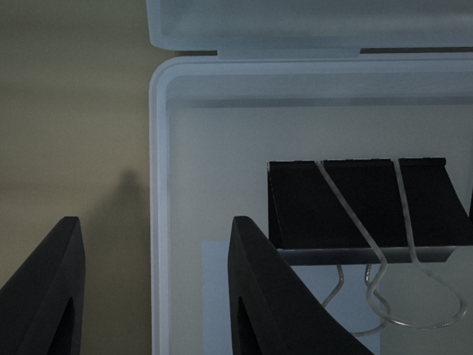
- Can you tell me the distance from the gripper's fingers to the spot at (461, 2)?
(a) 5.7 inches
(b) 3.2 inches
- (b) 3.2 inches
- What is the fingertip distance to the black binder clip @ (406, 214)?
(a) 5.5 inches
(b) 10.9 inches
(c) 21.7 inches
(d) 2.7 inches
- (d) 2.7 inches
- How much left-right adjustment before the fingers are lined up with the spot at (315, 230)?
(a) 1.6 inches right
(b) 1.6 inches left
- (a) 1.6 inches right
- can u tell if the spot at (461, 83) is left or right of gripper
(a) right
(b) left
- (a) right
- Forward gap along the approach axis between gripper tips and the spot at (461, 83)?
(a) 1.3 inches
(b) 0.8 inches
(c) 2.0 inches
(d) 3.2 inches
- (c) 2.0 inches
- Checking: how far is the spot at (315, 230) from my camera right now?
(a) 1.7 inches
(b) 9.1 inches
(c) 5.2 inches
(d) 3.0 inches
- (c) 5.2 inches
